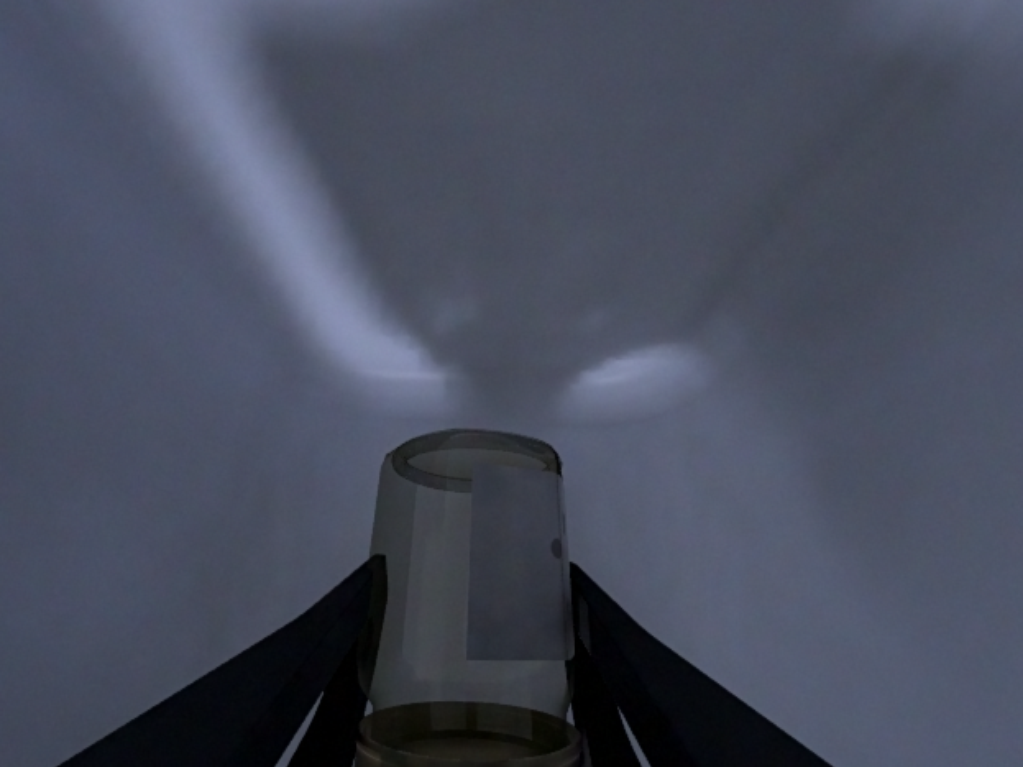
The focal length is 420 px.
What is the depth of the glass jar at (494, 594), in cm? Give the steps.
Real size ≈ 4.3 cm
Edge pixels: (371, 594), (571, 594)
Size in the image = 571 - 371 = 200 px
Distance = focal length × real size / size in the image = 420 × 4.3 / 200 = 9.0 cm
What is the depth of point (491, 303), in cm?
11.3
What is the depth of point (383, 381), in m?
0.15
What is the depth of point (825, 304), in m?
0.08
